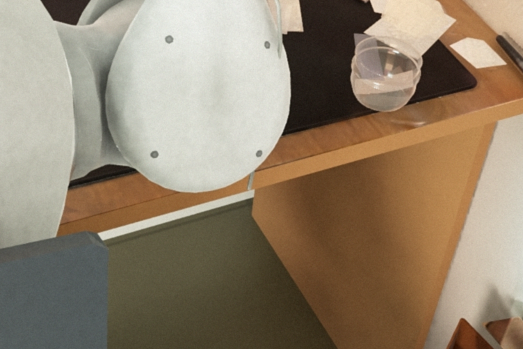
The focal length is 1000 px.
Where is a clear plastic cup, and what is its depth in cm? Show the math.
Location: (382, 95)
Edges: (377, 110), (392, 37)
Size in the image = √((392 - 377)² + (110 - 37)²) = 75 px
True size ≈ 8.4 cm
Depth = focal length × true size / size in the image = 1000 × 8.4 / 75 = 112.0 cm
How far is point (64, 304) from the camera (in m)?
0.443
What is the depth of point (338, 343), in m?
1.799
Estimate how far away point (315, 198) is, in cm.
173.4
